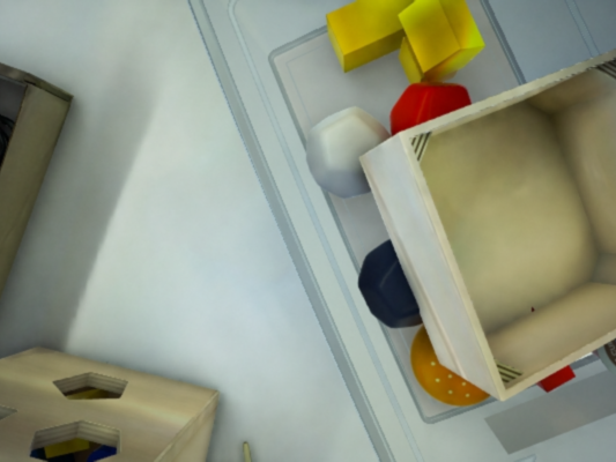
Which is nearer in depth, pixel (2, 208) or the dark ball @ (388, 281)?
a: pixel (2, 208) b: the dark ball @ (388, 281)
b
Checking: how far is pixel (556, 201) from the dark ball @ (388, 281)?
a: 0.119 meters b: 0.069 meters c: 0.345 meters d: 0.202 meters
a
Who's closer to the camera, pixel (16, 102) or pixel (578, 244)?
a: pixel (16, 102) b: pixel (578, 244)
b
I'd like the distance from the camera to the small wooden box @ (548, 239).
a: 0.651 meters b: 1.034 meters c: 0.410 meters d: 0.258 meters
d
